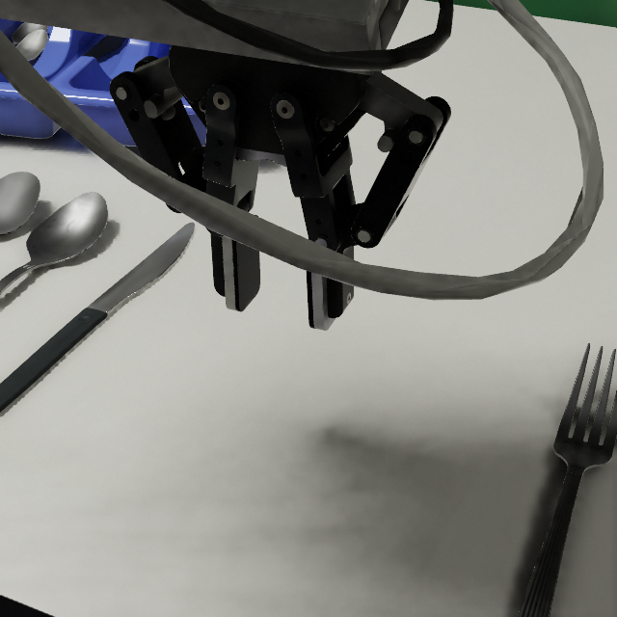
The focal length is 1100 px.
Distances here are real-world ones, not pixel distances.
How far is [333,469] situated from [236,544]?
0.060 m

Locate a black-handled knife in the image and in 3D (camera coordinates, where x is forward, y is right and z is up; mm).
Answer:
[40, 366], at (539, -132, -29)

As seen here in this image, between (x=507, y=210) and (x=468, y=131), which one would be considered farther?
(x=468, y=131)

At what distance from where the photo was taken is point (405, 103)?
39.1cm

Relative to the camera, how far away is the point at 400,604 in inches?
16.46

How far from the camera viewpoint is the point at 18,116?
2.475 feet

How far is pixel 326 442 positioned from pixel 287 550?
0.069 metres

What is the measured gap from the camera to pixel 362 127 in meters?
0.783

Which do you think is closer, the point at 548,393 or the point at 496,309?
the point at 548,393

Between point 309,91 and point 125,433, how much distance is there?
0.633 feet

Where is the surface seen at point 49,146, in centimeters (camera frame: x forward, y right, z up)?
(75.8, -17.9, 11.2)

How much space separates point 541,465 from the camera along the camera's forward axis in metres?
0.484

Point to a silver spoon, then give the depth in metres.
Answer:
[77, 221], 0.656 metres

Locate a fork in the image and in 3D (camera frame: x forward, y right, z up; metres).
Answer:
(549, 566), at (0.426, 0.093, -0.100)

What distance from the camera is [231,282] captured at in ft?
1.500

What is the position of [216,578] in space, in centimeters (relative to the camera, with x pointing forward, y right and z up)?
(42.9, -3.6, -10.6)

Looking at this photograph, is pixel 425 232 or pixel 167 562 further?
pixel 425 232

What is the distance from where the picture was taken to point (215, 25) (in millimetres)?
249

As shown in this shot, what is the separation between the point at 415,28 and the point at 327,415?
538 millimetres

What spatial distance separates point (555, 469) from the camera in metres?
0.481
